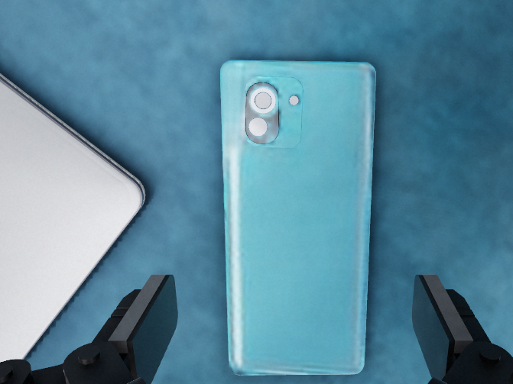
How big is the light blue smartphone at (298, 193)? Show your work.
Actual span ≈ 16.2 cm
Edge pixels: (298, 61), (298, 374)
Apparent span = 374 − 61 = 313 px
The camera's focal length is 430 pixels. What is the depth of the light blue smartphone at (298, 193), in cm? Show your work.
Depth = focal length × actual span / apparent span = 430 × 16.2 / 313 = 22.3 cm
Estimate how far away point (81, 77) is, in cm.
21.3
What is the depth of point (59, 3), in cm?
20.8
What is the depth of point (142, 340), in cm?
12.3
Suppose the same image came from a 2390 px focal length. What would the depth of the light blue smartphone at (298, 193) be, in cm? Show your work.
Depth = focal length × actual span / apparent span = 2390 × 16.2 / 313 = 123.7 cm
